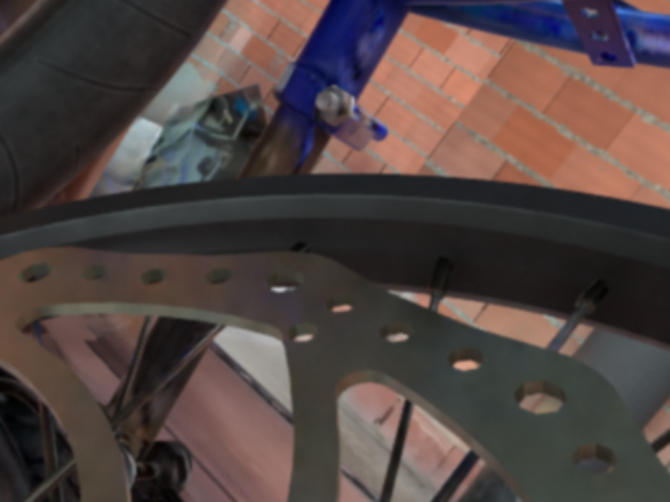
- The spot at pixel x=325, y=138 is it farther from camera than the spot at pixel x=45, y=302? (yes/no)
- Yes.
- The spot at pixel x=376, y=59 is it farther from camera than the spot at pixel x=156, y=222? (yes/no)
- Yes.
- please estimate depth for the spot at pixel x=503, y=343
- Estimated at 10.1 cm.
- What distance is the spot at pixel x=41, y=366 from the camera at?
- The spot at pixel x=41, y=366 sits about 10.8 cm away.
